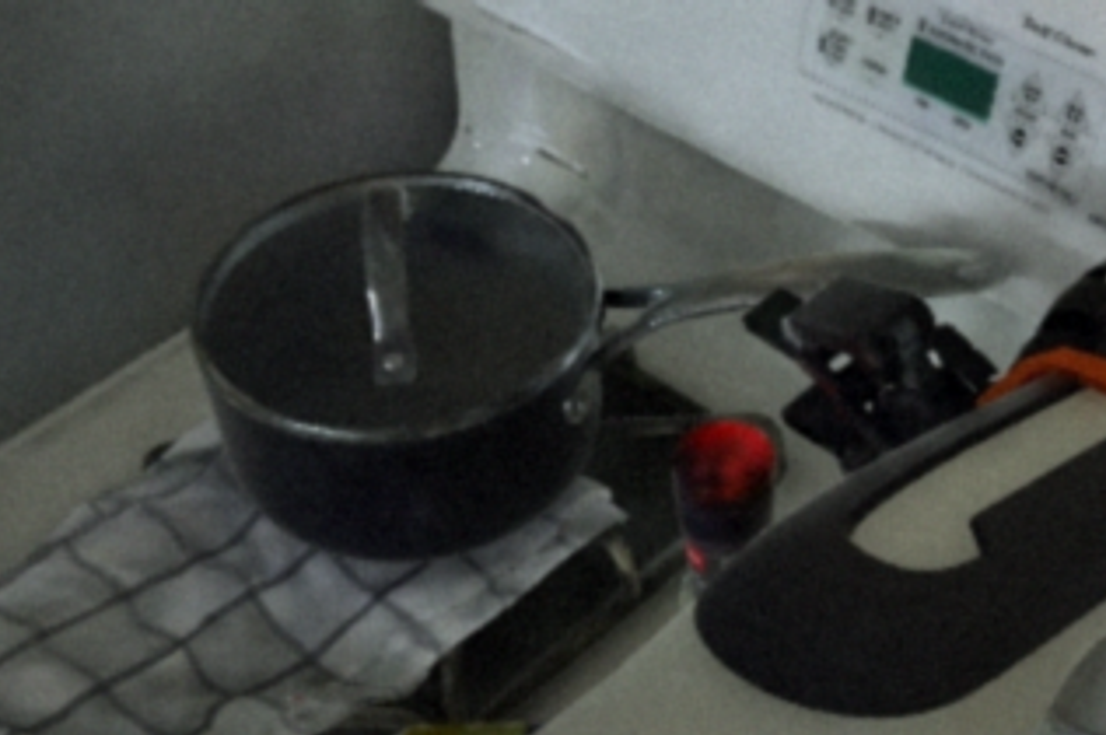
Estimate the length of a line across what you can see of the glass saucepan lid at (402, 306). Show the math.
Real size ≈ 16.9 cm
Endpoints: (189, 306), (598, 306)
Apparent size = 598 - 189 = 409 px
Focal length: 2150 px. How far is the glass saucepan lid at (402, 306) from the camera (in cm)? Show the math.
Depth = focal length × real size / apparent size = 2150 × 16.9 / 409 = 88.8 cm
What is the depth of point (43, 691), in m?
0.844
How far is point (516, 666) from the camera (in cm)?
93.9
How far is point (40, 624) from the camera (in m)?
0.869
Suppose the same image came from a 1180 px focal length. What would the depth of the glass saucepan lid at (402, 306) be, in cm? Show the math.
Depth = focal length × real size / apparent size = 1180 × 16.9 / 409 = 48.8 cm
